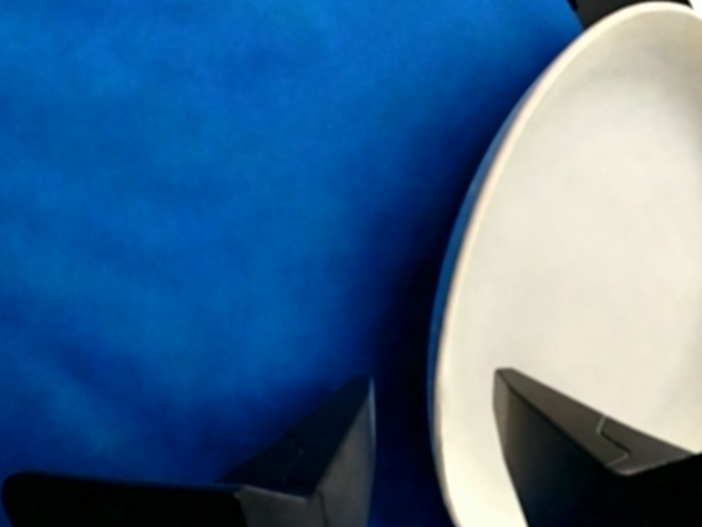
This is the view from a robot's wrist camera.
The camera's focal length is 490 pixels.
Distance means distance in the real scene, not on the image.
Prompt: Let me check the distance from the spot at pixel (x=539, y=486) to the spot at pixel (x=448, y=271). Tell me briefly.
Response: Approximately 1.8 inches.

Prompt: Let me check the distance from the spot at pixel (x=589, y=508) to the spot at pixel (x=63, y=156). Tell me briefly.
Response: Approximately 4.3 inches.

Prompt: Let me check the distance from the spot at pixel (x=667, y=277) to the spot at pixel (x=298, y=372). Tell me briefly.
Response: Approximately 5.9 inches.

